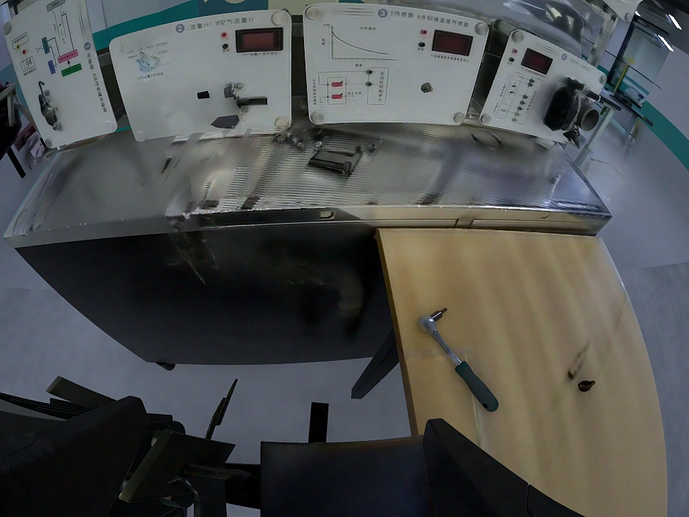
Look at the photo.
Across and up/down, how far is the spot at pixel (152,486) from where the TCP is pointing?
A) 14.8 centimeters to the right, 16.6 centimeters down
B) 14.8 centimeters to the right, 16.6 centimeters up
C) 14.8 centimeters to the left, 16.6 centimeters down
D) 14.8 centimeters to the left, 16.6 centimeters up
=> C
How far do the arm's fingertips sit from the ratchet wrench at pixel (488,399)?
A) 33.1 centimeters
B) 7.9 centimeters
C) 16.2 centimeters
D) 3.9 centimeters
=> A
Horizontal alignment with the spot at pixel (163,451) requires moving which way, left or right?
A) right
B) left
=> B
Could you tell me how far to the left or right the spot at pixel (398,511) is from the fingers?
A) 6.9 centimeters to the left
B) 6.9 centimeters to the right
=> B
Looking at this wrist-camera photo, should the end effector go up or down to be pointed right at the spot at pixel (398,511)?
A) up
B) down
=> B
